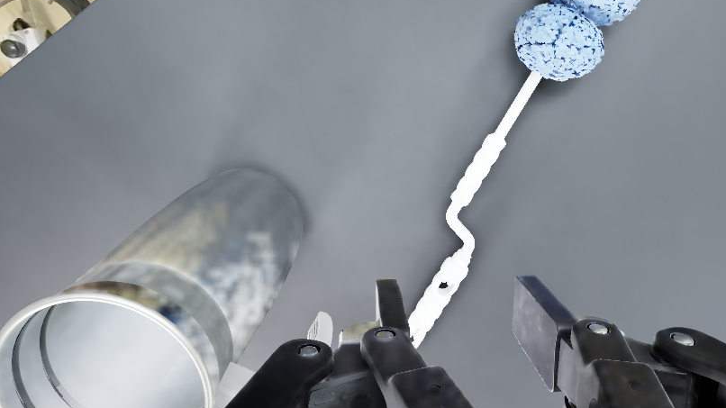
To line up with the brush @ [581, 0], the gripper must shift right.
Measured against the claw, the silver flask @ [213, 261] lies left.
The forward offset of the brush from the gripper's fingertips along the gripper's pointing direction is 172mm.
The gripper-frame vertical offset from the gripper line to the brush comes out to 125mm up.
To line the gripper up with the spot at [137, 115], it should move 203mm left and 49mm up.
